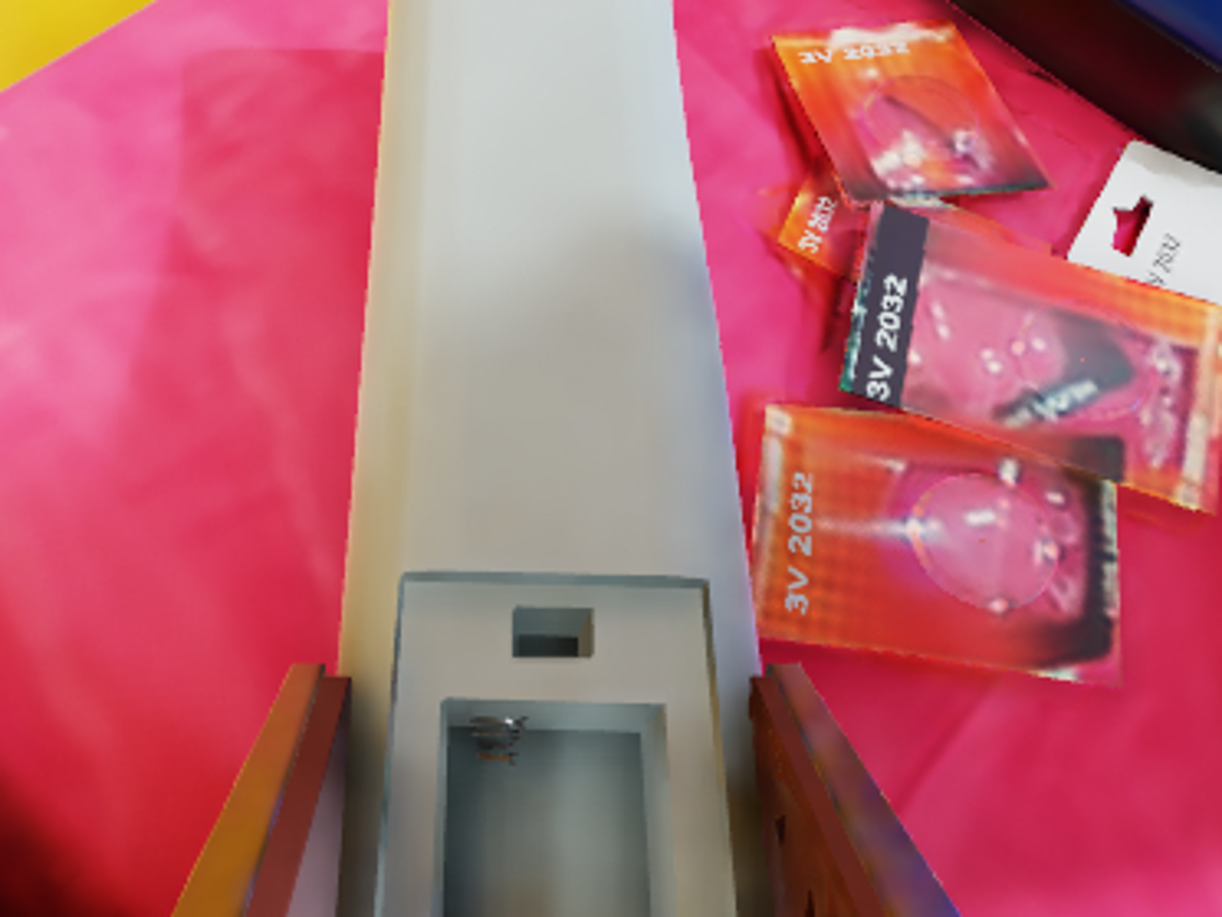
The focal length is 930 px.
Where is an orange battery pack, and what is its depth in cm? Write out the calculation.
Position in the image: (1131, 396)
Opposite edges: (854, 302), (1221, 411)
Size in the image = sqrt((1221 - 854)^2 + (411 - 302)^2) = 383 px
Actual size ≈ 6.6 cm
Distance = focal length * actual size / size in the image = 930 * 6.6 / 383 = 16.0 cm
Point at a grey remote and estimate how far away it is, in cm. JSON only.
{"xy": [592, 494], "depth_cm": 10.6}
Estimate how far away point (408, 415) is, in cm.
11.1
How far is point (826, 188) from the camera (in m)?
0.191
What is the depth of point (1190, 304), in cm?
17.4
